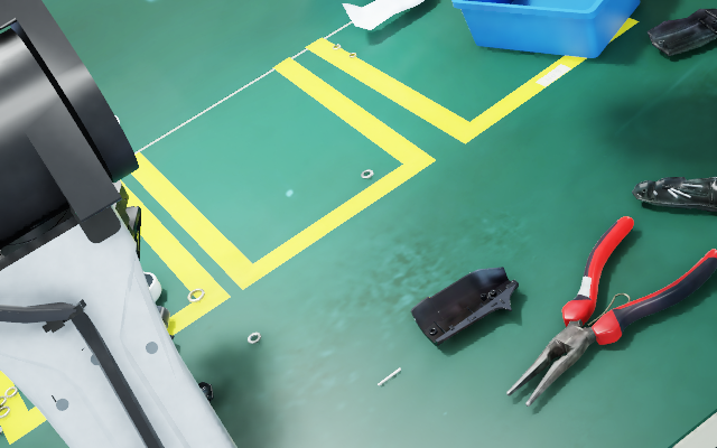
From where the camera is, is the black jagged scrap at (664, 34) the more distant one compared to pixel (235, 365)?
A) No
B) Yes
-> B
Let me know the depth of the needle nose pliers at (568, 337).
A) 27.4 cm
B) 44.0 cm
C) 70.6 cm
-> C
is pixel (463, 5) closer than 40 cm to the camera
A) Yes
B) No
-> B
